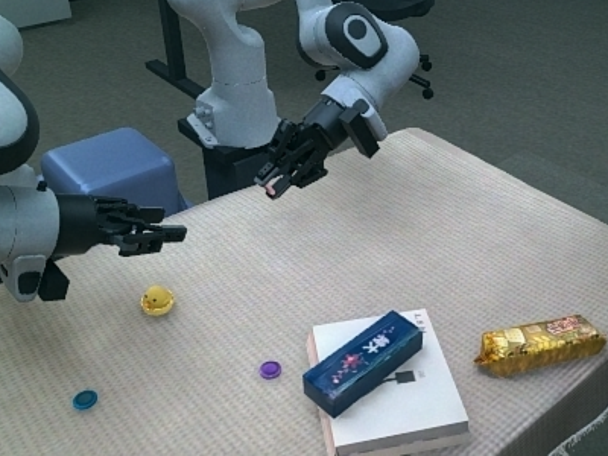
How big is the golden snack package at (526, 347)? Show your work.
Actual span ~ 18.5 cm
Opposite edges: (476, 358), (602, 332)
Apparent span = sqrt((602 - 476)**2 + (358 - 332)**2) = 129 px
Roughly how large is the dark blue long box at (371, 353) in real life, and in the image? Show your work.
Actual span ~ 16.8 cm
Opposite edges: (313, 401), (411, 322)
Apparent span = sqrt((411 - 313)**2 + (401 - 322)**2) = 126 px
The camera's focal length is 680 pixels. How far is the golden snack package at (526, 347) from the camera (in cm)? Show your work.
Distance = focal length * actual span / apparent span = 680 * 18.5 / 129 = 97.5 cm
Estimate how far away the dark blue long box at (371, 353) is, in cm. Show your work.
Distance = focal length * actual span / apparent span = 680 * 16.8 / 126 = 90.7 cm
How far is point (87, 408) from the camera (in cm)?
87.3
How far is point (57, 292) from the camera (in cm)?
79.8
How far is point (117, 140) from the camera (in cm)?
143.0
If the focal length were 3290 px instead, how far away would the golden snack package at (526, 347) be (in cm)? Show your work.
Distance = focal length * actual span / apparent span = 3290 * 18.5 / 129 = 471.8 cm
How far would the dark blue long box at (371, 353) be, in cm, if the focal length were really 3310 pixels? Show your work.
Distance = focal length * actual span / apparent span = 3310 * 16.8 / 126 = 441.3 cm
